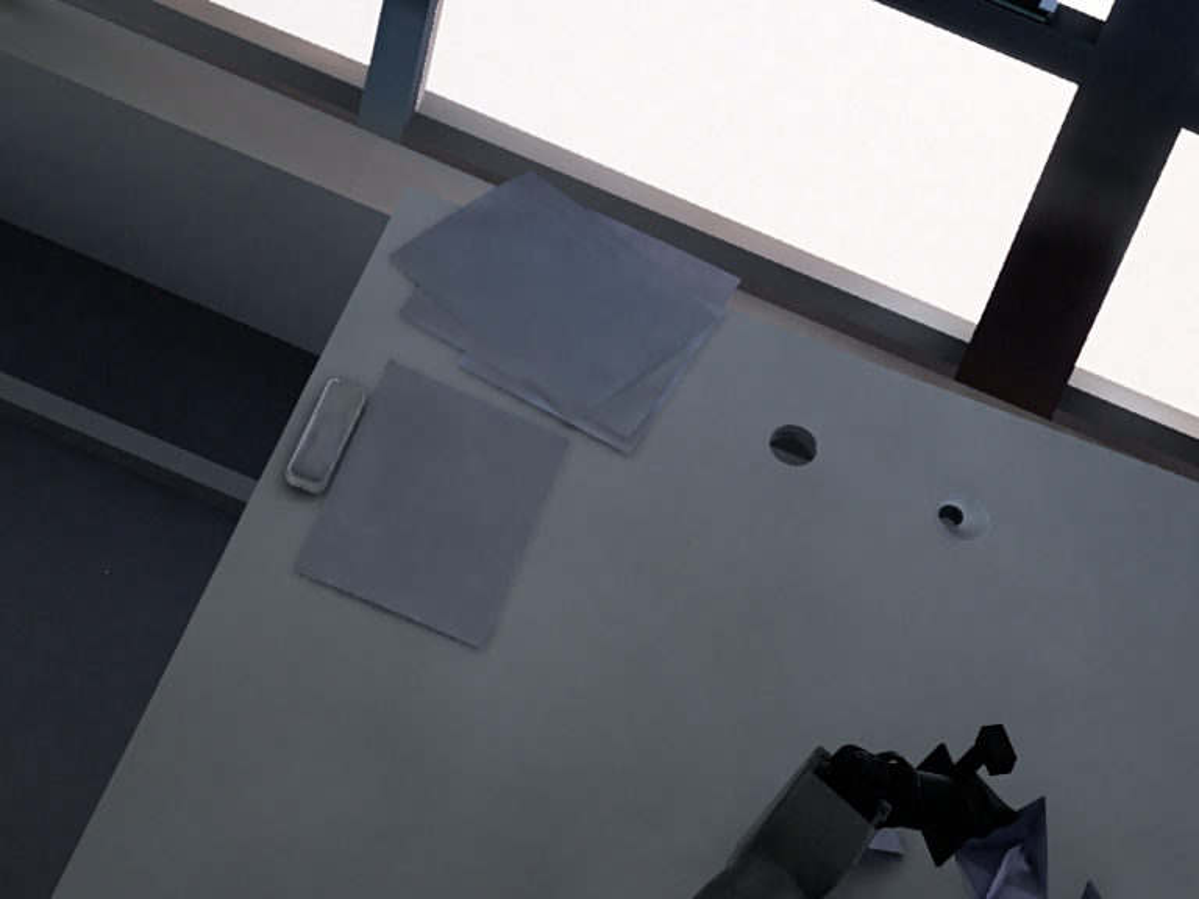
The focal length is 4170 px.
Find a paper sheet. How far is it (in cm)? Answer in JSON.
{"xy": [637, 397], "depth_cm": 444.1}
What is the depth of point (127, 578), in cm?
505.8
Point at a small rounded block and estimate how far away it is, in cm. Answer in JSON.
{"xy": [341, 394], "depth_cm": 436.0}
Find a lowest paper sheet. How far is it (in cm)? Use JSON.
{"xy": [693, 277], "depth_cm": 454.7}
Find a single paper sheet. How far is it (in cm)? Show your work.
Location: (400, 487)
Edges: (342, 464), (527, 542)
Size in the image = √((527 - 342)² + (542 - 464)²) = 201 px
Real size ≈ 20.9 cm
Depth = focal length × real size / size in the image = 4170 × 20.9 / 201 = 433.6 cm
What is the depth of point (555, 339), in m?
4.464
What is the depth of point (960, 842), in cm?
401.1
